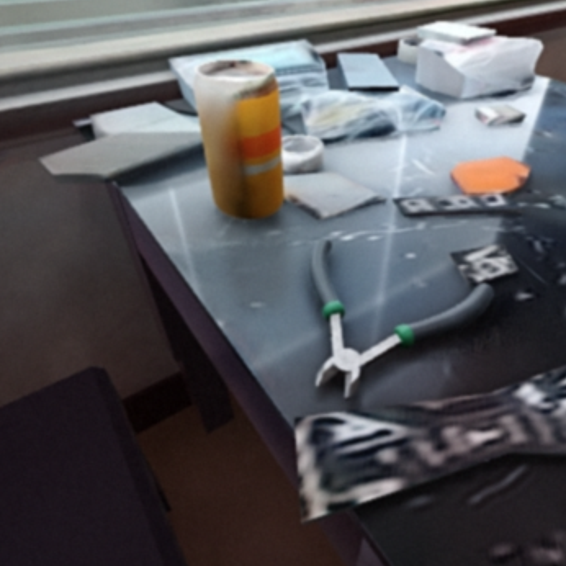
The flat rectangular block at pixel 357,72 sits 49.8cm from the camera.
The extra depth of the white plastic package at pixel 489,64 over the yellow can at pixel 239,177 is 19.5cm.
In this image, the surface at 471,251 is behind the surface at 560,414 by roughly 8.8cm.
